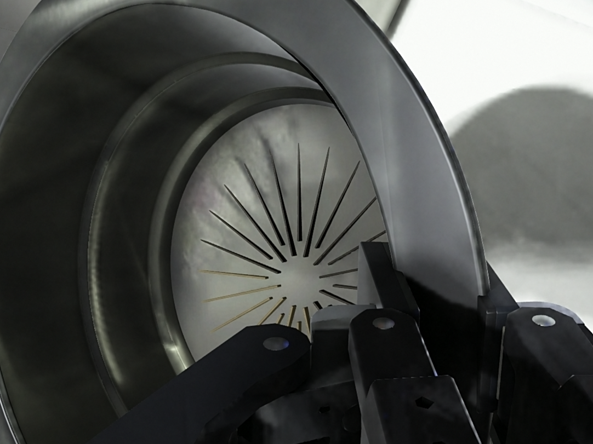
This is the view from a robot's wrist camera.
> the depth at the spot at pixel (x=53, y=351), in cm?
25.5 centimeters
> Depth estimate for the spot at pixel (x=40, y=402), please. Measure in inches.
9.6 inches
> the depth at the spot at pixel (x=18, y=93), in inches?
8.8 inches
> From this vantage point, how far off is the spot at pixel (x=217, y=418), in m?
0.101 meters
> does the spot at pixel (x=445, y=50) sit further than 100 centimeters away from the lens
No
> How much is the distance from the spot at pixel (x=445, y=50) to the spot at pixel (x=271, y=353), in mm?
369 millimeters
